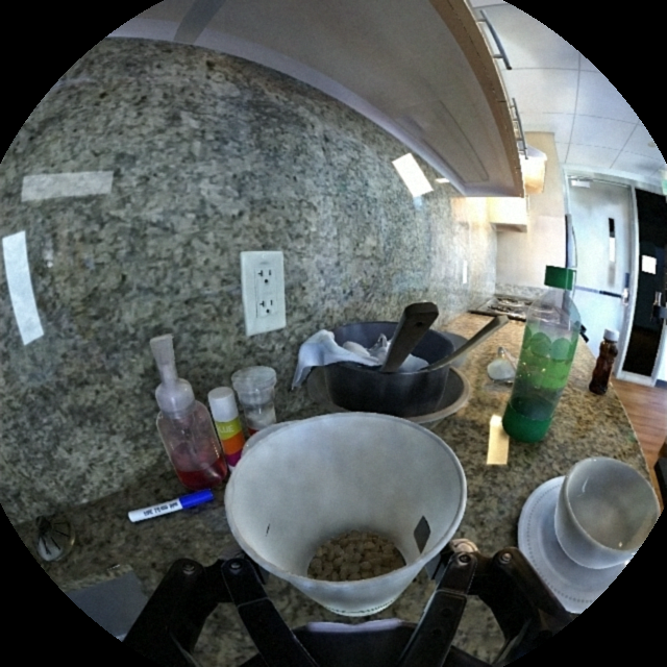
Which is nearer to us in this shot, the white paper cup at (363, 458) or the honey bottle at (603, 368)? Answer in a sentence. I'd say the white paper cup.
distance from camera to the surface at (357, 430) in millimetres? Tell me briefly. 123 mm.
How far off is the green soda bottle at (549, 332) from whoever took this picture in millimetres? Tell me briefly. 238 mm.
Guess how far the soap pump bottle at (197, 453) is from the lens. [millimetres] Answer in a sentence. The soap pump bottle at (197, 453) sits about 228 mm away.
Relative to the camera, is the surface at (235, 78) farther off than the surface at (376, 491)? Yes
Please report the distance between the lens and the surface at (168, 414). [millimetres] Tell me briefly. Close to 217 mm.
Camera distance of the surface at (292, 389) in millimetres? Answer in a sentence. It's roughly 399 mm from the lens.
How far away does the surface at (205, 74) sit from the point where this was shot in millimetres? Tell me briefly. Around 185 mm.
